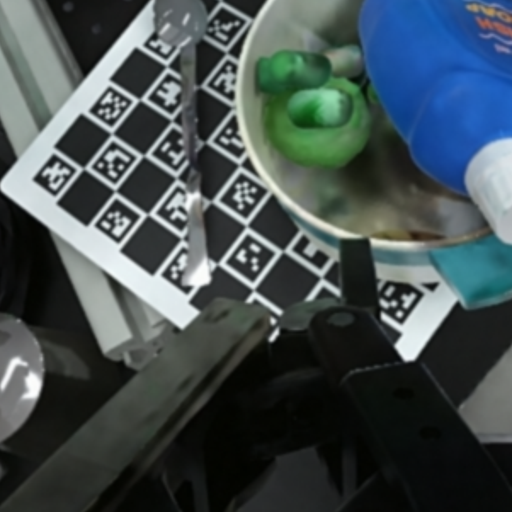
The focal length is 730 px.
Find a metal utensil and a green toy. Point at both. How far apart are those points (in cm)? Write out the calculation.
Metal utensil: at (179, 9), depth ≈ 33.4 cm
Green toy: at (301, 84), depth ≈ 26.6 cm
Gap across the image ≈ 7.8 cm
Depth gap = 33.4 - 26.6 = 6.8 cm
Straight-line distance = sqrt(gap across the image^2 + depth gap^2) = sqrt(7.8^2 + 6.8^2) = 10.3 cm
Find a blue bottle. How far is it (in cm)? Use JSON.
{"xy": [466, 92], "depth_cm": 21.9}
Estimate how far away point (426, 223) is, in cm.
29.5
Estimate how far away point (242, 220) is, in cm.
31.1
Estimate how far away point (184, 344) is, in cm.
11.3
